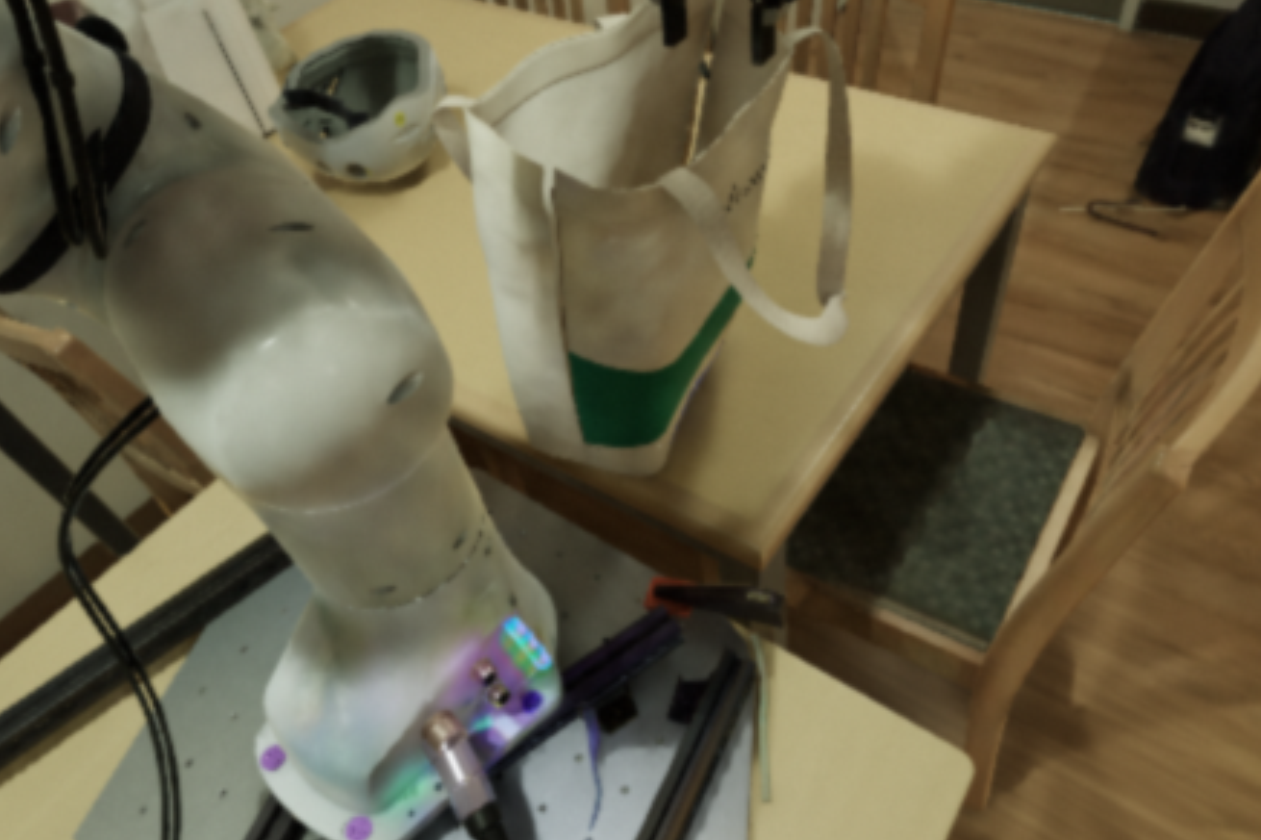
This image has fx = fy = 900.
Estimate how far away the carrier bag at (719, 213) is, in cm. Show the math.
Real size: about 31.6 cm
Endpoints: (490, 281), (851, 175)
Size in pixels = sqrt((851 - 490)^2 + (281 - 175)^2) = 376 px
Depth = focal length * real size / size in pixels = 900 * 31.6 / 376 = 75.6 cm
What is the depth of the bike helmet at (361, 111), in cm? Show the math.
Real size: about 22.3 cm
Endpoints: (288, 148), (441, 72)
Size in pixels = sqrt((441 - 288)^2 + (148 - 72)^2) = 171 px
Depth = focal length * real size / size in pixels = 900 * 22.3 / 171 = 117.4 cm
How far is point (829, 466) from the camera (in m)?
0.872
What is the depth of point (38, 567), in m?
1.692
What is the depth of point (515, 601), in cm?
58.2
